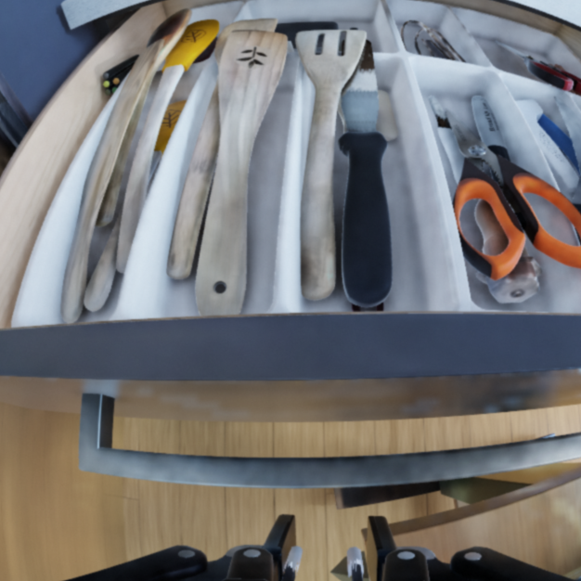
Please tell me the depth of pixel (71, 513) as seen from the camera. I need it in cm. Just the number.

82.0

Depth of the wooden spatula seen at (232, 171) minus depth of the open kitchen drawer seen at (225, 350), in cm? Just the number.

14.0

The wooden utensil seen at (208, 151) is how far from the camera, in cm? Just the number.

24.9

